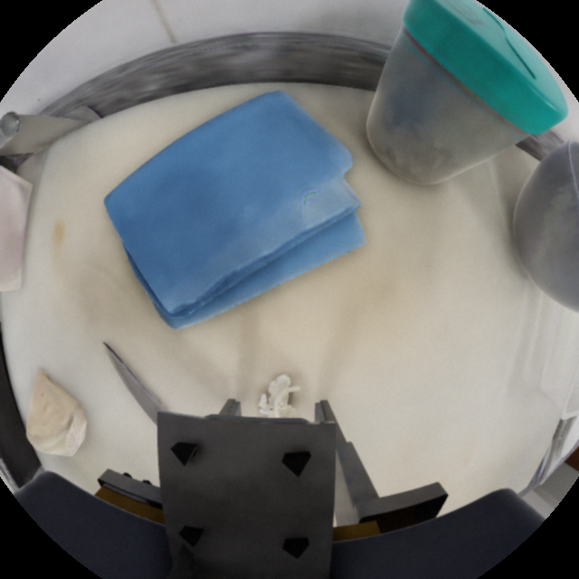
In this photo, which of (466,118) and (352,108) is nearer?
(466,118)

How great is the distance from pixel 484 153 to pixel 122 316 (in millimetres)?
240

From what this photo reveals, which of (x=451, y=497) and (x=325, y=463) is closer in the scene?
(x=325, y=463)

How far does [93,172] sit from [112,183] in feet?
0.110

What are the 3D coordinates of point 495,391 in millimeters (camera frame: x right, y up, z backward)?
(186, -92, -143)

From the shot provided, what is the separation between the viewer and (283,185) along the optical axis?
127mm

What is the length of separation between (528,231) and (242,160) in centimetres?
21.2

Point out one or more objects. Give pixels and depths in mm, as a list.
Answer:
- pale beige food [61, 423]: 113 mm
- silver knife [152, 404]: 137 mm
- food scraps [279, 403]: 133 mm
- folded blue cloth [217, 195]: 125 mm
- steel scraper [77, 125]: 128 mm

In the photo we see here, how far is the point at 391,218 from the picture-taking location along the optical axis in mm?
140

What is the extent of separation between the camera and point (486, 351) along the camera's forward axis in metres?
0.142

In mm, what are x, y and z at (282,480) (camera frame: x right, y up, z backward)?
(-1, -27, -26)

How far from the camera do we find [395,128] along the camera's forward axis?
0.324 ft

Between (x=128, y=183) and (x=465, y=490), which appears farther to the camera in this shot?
(x=465, y=490)

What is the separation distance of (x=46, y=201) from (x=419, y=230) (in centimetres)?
33.6

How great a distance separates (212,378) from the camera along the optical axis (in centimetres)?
14.1

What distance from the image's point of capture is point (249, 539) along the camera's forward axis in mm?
21

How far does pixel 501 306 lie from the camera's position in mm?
142

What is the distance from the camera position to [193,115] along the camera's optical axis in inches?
5.40
